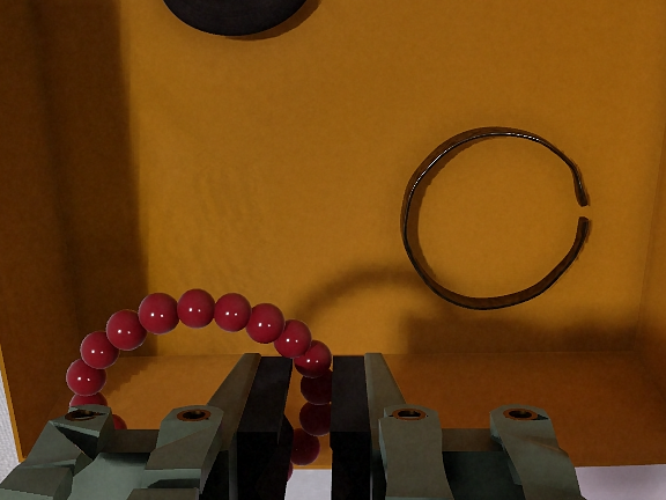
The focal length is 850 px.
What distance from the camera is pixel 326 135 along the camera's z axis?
0.272 m

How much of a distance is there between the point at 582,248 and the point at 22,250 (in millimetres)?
180

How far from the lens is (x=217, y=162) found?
0.905 ft

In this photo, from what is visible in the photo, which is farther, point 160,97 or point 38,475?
point 160,97

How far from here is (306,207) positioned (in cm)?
28.2

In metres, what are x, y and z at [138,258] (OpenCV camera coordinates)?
(-0.066, 0.003, 0.289)

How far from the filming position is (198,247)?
0.287 m

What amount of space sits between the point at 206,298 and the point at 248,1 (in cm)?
10.1

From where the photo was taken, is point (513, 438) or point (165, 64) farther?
point (165, 64)

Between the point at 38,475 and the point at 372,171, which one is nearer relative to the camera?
the point at 38,475

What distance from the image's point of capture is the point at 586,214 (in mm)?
282

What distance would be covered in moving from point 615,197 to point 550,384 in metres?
0.066

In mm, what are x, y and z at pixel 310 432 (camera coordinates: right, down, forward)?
(-5, 44, 205)

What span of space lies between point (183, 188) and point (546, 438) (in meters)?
0.171

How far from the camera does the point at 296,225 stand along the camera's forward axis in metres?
0.284

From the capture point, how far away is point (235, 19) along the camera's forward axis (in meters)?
0.248

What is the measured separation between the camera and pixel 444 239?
0.286 meters
